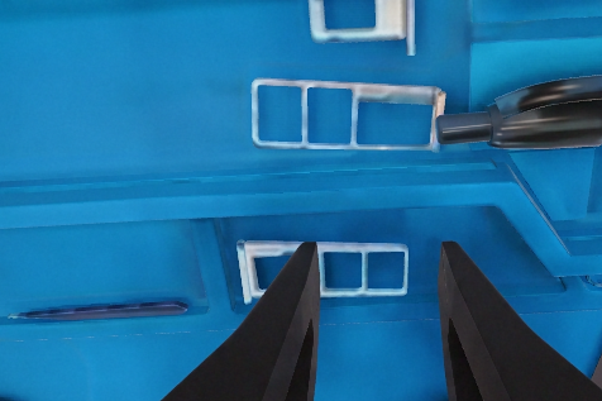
With respect to the gripper tips, the lateral displacement of the sim tray at pixel column 364, row 252 is 3 mm to the left.
The estimated depth of the sim tray at pixel column 364, row 252 from the camera is 116 mm.
The approach-axis offset between the TCP and the long sim tray at pixel column 381, row 89 is 11 mm.
The lateral move that lines the hand up with the spot at column 343, row 162 is 8 mm to the left.
